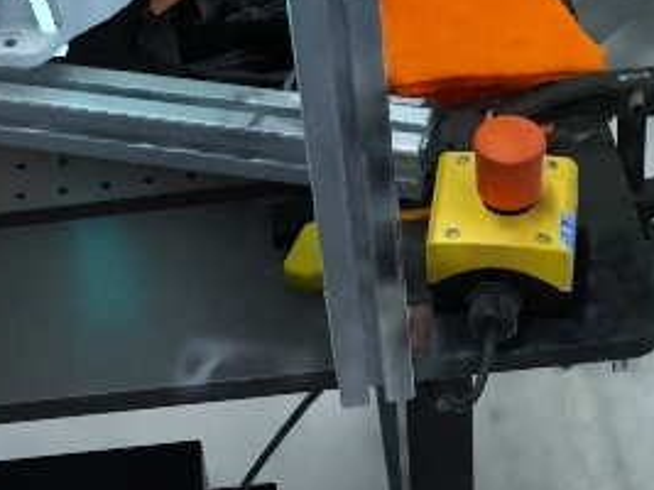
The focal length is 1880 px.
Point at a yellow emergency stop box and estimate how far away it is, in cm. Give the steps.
Position in the image: (513, 233)
Edges: (428, 223), (575, 232)
Size in pixels = √((575 - 428)² + (232 - 223)²) = 147 px
True size ≈ 7.7 cm
Depth = focal length × true size / size in pixels = 1880 × 7.7 / 147 = 98.5 cm
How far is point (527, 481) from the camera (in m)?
1.873
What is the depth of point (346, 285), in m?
0.924
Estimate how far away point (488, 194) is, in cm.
99.2
